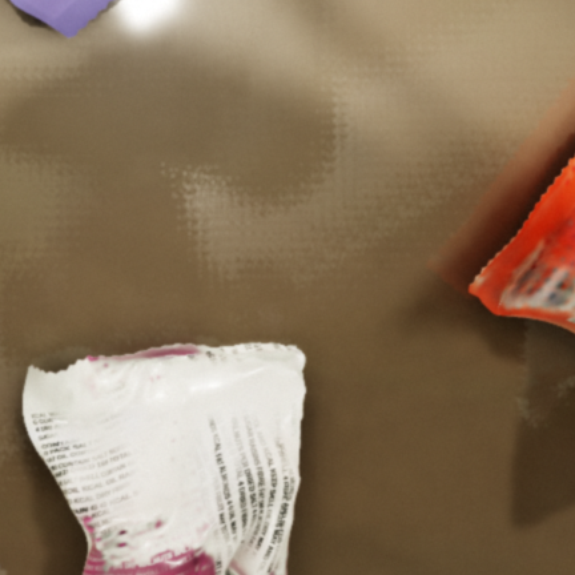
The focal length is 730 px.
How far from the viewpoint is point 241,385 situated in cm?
20.2

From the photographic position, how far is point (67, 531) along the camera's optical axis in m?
0.204

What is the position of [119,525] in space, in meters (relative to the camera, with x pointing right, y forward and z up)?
(-0.043, 0.175, -0.060)

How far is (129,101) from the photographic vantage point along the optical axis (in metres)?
0.182

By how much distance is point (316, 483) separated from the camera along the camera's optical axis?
0.216 metres

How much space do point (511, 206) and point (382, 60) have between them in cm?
5.2

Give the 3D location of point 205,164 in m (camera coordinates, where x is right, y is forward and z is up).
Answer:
(-0.021, 0.188, 0.030)

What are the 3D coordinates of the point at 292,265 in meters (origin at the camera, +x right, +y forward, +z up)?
(0.000, 0.199, 0.005)

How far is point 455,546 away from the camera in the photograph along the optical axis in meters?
0.230

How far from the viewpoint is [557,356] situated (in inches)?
8.68

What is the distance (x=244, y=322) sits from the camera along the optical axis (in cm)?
20.0

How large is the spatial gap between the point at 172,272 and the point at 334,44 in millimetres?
68

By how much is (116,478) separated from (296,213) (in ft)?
0.273

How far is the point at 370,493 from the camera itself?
0.722ft

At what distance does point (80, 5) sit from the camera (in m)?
0.169
